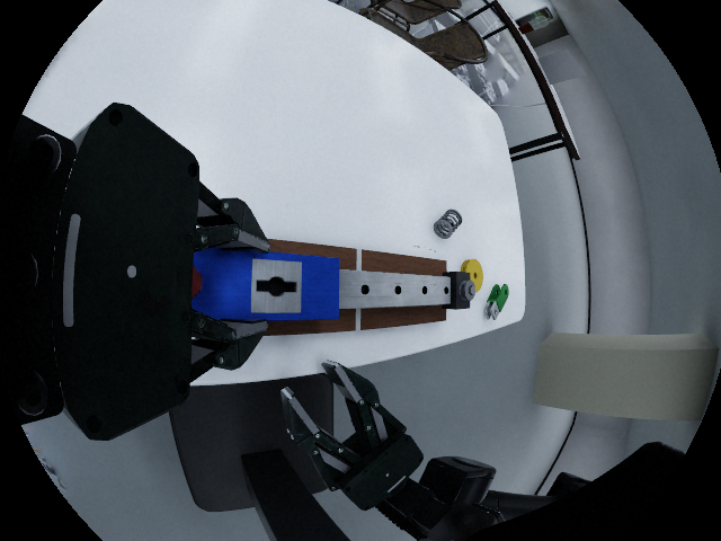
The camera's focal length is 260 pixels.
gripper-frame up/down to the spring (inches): up 3.3
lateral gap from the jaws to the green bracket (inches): right 11.4
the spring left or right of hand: right
